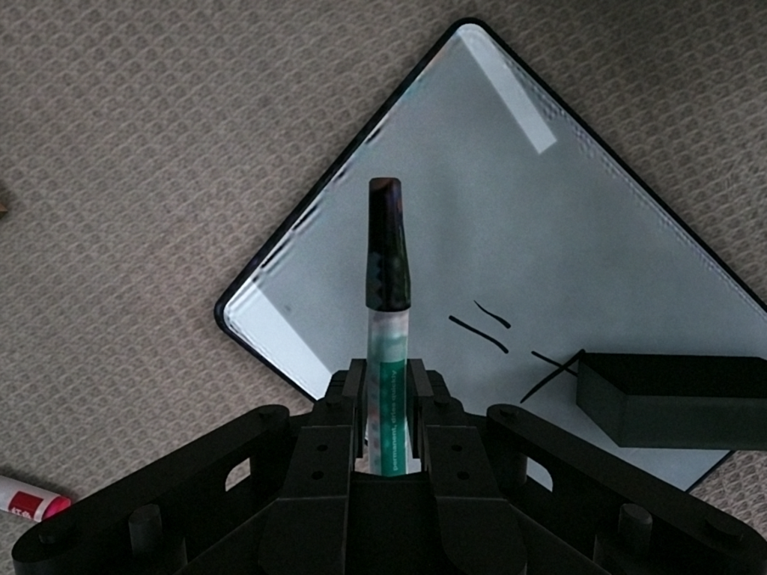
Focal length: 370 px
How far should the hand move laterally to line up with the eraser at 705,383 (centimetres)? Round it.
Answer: Right by 16 cm
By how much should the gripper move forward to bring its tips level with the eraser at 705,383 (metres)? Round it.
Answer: 0.03 m
